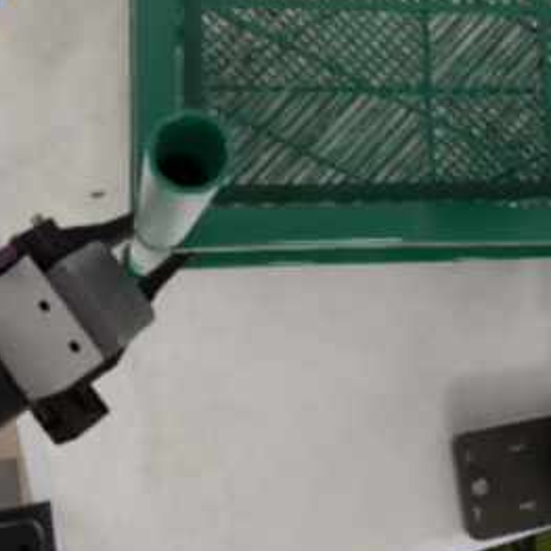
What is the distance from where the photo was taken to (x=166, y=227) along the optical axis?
13.40 inches

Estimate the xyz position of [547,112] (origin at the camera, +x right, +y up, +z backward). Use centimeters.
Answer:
(13.7, 8.1, -52.5)

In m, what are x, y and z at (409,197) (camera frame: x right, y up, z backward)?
(0.064, 0.037, -0.513)

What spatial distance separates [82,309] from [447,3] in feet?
0.767

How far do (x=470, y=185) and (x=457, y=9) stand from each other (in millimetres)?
89

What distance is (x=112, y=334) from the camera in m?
0.433

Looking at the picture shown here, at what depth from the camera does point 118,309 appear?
43.6cm

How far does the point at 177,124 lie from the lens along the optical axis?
26.2cm

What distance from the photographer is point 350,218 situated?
447 mm

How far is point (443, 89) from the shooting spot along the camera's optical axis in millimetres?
738

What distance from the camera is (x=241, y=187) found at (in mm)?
502

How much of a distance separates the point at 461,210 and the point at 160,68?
142 mm

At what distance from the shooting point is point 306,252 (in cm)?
66.0
